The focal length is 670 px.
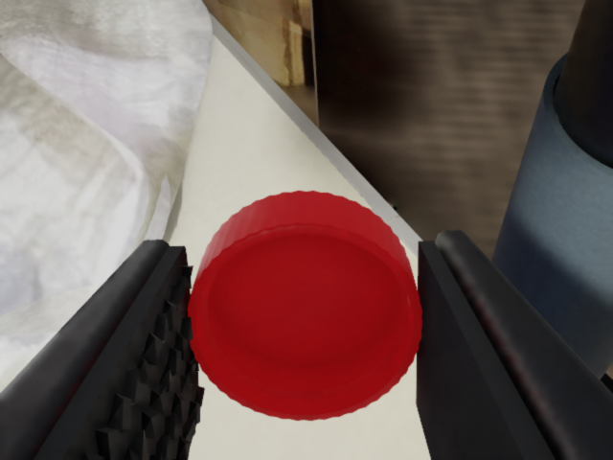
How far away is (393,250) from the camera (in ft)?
0.28

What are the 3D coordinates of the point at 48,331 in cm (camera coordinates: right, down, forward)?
(-11.6, 4.5, 30.3)

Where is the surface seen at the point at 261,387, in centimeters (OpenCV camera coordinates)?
(-0.6, 2.2, 9.5)

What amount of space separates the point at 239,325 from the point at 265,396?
1.1 centimetres

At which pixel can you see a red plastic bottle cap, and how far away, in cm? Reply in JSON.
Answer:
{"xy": [282, 309], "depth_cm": 9.7}

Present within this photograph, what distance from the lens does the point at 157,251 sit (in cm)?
8.4

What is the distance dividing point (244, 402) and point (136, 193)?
0.903 ft

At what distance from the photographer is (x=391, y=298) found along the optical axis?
0.10 metres

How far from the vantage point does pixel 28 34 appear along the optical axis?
390 mm

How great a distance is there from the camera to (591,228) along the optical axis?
0.56 metres

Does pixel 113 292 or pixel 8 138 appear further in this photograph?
pixel 8 138

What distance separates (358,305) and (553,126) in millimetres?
490

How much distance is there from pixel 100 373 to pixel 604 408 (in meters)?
0.04

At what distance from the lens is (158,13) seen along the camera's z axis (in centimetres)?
42.6

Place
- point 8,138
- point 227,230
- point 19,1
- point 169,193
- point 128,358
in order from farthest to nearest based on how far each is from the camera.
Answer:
1. point 19,1
2. point 8,138
3. point 169,193
4. point 227,230
5. point 128,358

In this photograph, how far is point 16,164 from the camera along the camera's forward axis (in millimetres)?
370

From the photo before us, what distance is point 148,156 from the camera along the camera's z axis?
34.4 cm

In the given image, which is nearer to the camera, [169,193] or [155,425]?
[155,425]
